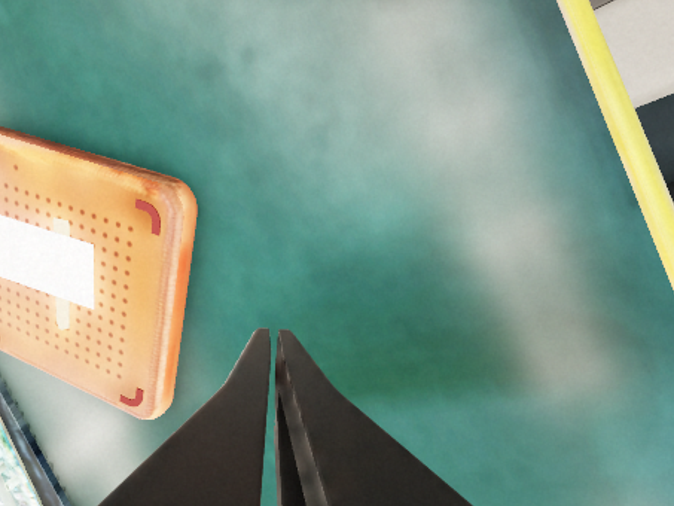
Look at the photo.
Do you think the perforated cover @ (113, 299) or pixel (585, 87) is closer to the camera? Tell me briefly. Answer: Going with pixel (585, 87).
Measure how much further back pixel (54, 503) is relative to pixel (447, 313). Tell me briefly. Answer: 0.095 meters more distance.
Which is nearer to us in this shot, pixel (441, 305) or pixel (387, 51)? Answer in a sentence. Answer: Pixel (387, 51) is nearer the lens.
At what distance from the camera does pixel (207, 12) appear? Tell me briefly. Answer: Depth: 0.156 meters.
